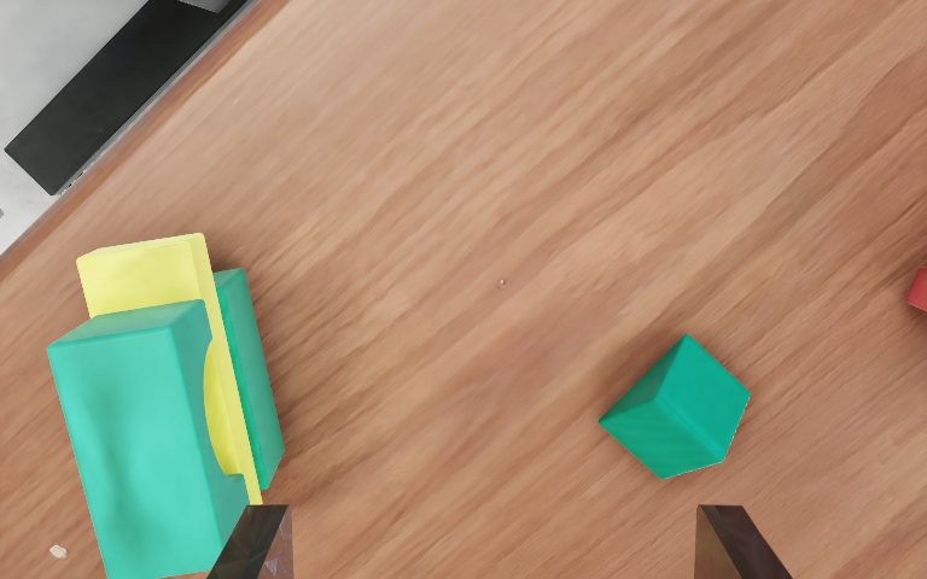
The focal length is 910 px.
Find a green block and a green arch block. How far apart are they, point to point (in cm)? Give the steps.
Green block: pixel (664, 426), depth: about 27.1 cm
Green arch block: pixel (163, 512), depth: about 21.2 cm
Difference in the image plane: about 13.0 cm
Depth difference = 27.1 - 21.2 = 5.9 cm
Straight-line distance = sqrt(difference in the image plane^2 + depth difference^2) = sqrt(13.0^2 + 5.9^2) = 14.3 cm
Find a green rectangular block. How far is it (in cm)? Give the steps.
Pixel: (264, 440)
Opposite edges: (228, 270), (273, 475)
Span in pixels = sqrt((273 - 228)^2 + (475 - 270)^2) = 210 px
True span: about 6.1 cm
Depth = focal length * true span / span in pixels = 910 * 6.1 / 210 = 26.4 cm
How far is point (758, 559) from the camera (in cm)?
13.2
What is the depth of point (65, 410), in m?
0.207
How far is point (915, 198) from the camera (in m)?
0.275
